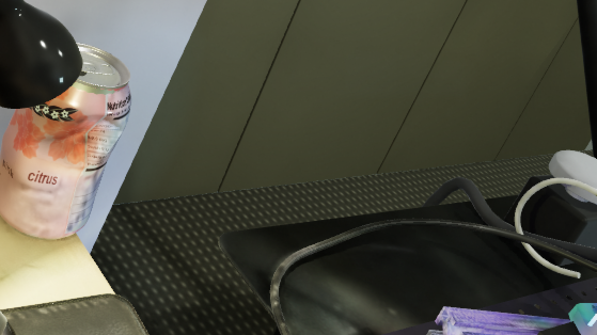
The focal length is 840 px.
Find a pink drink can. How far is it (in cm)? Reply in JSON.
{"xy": [51, 143], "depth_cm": 51.9}
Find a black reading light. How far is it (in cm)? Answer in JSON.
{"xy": [15, 49], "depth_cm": 25.2}
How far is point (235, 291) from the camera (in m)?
1.797
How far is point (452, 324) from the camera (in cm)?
58.4
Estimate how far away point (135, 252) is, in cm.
180.3
